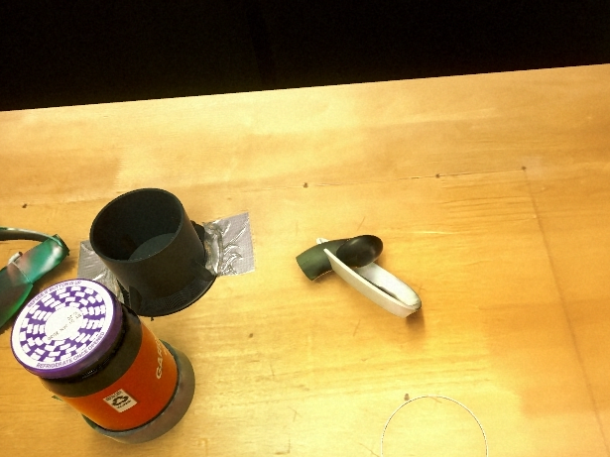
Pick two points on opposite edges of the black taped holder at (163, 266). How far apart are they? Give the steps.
Actual size: about 12.4 cm
Edge pixels: (89, 237), (233, 275)
Apparent size = sqrt((233 - 89)^2 + (275 - 237)^2) = 149 px
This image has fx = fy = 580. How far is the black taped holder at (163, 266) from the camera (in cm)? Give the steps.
Distance from the camera = focal length * actual size / apparent size = 580 * 12.4 / 149 = 48.3 cm
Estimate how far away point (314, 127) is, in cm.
63.5
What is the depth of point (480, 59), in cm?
98.5
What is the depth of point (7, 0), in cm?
85.3
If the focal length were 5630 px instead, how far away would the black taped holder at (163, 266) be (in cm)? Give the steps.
Distance from the camera = focal length * actual size / apparent size = 5630 * 12.4 / 149 = 468.5 cm
